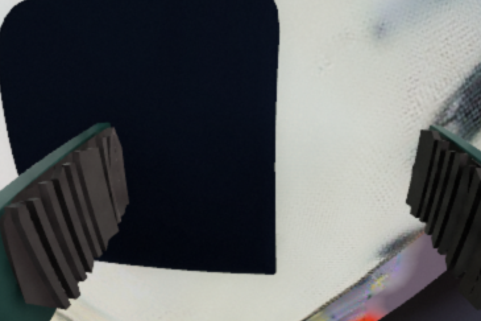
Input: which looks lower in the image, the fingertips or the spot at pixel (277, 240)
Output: the spot at pixel (277, 240)
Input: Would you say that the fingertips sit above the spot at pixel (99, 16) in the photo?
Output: no
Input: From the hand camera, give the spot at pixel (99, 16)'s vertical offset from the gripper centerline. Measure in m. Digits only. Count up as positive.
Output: 0.046
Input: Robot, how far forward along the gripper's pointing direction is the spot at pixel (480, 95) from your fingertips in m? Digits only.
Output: 0.042
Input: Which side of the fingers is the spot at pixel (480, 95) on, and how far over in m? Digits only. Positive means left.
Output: -0.092
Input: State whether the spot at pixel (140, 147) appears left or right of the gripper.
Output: left
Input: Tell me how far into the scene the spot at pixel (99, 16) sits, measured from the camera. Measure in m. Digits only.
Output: 0.093
